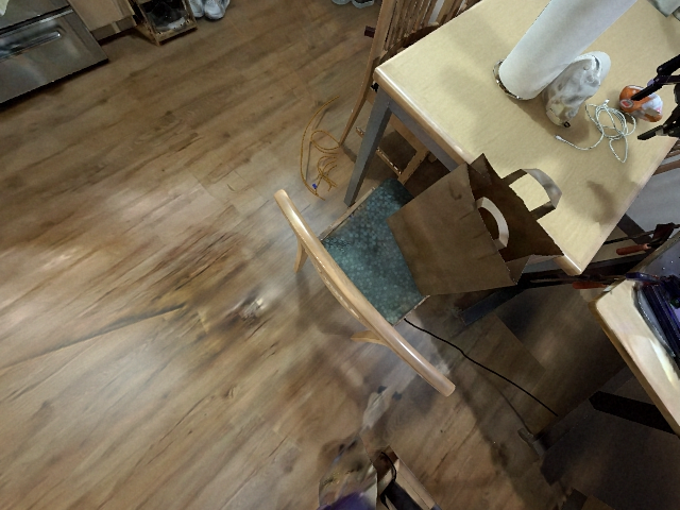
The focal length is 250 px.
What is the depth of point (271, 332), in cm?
119.9
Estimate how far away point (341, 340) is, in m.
1.24
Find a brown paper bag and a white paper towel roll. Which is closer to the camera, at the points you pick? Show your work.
Brown paper bag: at (439, 234), depth ≈ 68.3 cm
White paper towel roll: at (574, 28), depth ≈ 55.7 cm
Comparison: 55.7 < 68.3
Closer: white paper towel roll
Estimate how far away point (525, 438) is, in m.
1.21
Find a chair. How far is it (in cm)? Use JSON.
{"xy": [367, 272], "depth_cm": 86.1}
